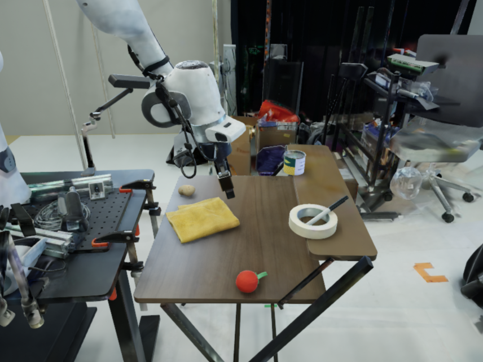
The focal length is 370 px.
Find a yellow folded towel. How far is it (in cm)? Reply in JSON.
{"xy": [205, 221], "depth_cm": 106.6}
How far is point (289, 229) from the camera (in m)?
1.08
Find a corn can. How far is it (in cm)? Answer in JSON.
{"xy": [293, 159], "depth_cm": 107.4}
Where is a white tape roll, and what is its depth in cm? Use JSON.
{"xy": [310, 232], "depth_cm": 81.1}
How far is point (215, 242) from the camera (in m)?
1.02
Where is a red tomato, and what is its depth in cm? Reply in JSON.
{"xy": [247, 282], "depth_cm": 82.2}
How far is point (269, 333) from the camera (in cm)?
160.6
